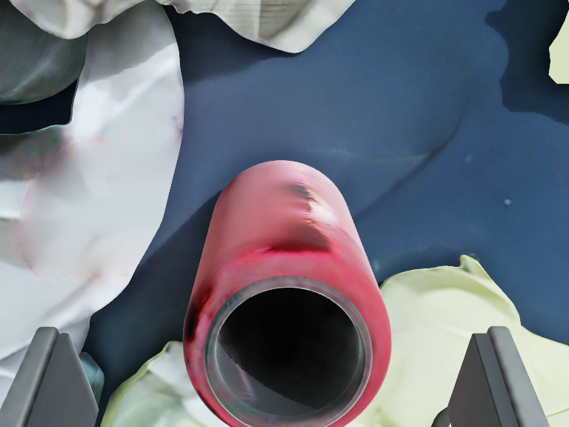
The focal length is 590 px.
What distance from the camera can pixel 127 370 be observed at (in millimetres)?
266

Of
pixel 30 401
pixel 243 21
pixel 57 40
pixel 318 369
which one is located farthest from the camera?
pixel 243 21

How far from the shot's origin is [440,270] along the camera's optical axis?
0.794 feet

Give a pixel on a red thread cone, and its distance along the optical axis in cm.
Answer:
[302,266], 11.8 cm

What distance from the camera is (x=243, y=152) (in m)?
0.248

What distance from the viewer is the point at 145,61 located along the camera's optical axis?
196mm

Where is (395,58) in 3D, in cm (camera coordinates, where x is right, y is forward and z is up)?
(4.6, 24.2, 6.4)

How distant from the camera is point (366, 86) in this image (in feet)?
0.800

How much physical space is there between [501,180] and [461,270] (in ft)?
0.147

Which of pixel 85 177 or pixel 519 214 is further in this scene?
pixel 519 214

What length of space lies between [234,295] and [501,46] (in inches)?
7.10

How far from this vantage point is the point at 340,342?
0.153m

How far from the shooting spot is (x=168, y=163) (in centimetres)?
21.7

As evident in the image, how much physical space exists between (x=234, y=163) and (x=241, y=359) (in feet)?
0.379

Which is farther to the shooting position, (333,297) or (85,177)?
(85,177)

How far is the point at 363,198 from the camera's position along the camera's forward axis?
0.253 m

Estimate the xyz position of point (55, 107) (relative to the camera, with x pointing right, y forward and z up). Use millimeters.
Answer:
(-95, 244, 44)

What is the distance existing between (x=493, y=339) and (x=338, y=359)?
4.3 centimetres
